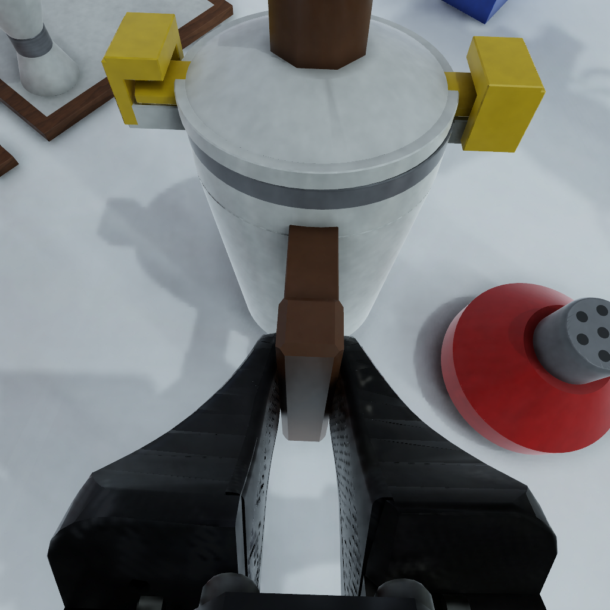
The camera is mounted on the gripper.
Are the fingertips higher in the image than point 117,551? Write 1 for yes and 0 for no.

1

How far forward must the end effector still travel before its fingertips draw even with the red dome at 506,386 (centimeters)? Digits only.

2.6

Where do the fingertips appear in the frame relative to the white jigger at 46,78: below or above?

below

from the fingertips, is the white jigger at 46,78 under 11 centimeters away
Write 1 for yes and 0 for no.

0

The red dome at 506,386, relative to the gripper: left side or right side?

right

